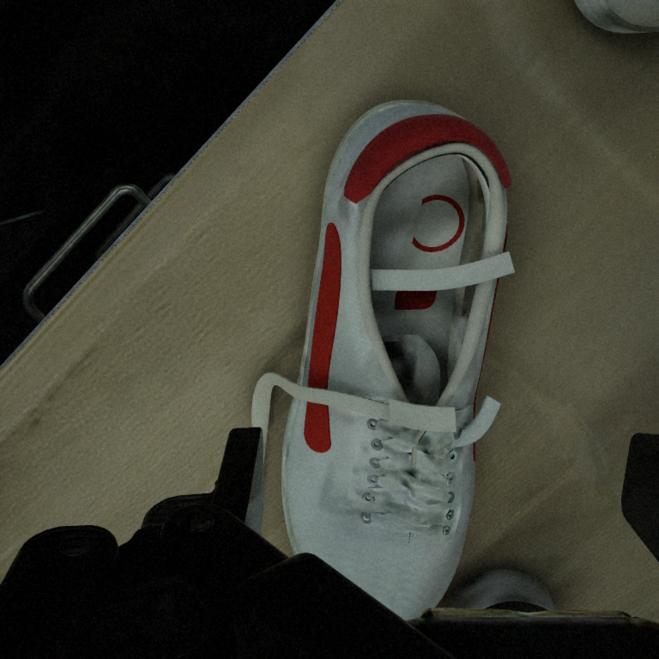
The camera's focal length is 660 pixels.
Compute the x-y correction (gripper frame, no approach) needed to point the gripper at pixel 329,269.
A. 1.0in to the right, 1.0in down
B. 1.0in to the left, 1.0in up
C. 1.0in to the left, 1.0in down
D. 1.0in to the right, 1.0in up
B
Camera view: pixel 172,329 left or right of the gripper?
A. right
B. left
B
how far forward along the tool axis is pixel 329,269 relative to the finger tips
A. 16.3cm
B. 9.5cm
B
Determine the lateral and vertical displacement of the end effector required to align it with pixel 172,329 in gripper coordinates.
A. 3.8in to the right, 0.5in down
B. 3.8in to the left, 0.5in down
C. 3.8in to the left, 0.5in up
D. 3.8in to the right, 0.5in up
B
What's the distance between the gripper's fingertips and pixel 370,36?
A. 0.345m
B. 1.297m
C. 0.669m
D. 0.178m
D
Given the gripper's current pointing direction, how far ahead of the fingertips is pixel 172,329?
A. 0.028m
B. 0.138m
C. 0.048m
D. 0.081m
B
